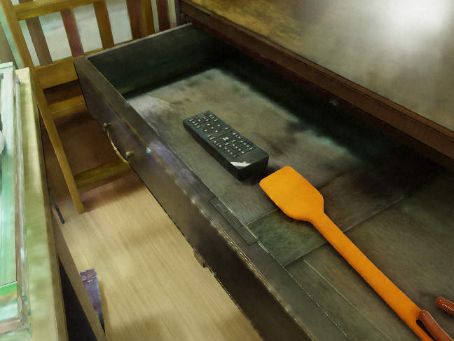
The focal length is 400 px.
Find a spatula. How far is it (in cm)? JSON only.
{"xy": [295, 187], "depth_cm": 49.9}
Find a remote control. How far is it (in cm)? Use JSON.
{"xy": [243, 158], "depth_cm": 54.4}
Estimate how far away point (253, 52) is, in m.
0.619
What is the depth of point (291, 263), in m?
0.445
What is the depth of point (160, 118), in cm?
68.2
